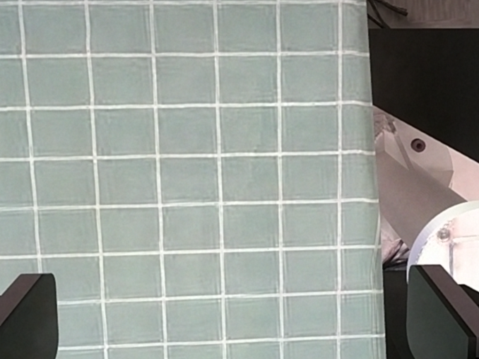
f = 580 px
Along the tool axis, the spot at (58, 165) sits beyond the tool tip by 30 centimeters.
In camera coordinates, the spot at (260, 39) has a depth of 43 centimeters.
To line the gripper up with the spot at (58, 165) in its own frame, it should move 13 centimeters left and 3 centimeters down.
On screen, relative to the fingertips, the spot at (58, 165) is higher.
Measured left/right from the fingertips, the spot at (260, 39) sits 2 centimeters right.
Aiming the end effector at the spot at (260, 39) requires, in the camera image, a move up.
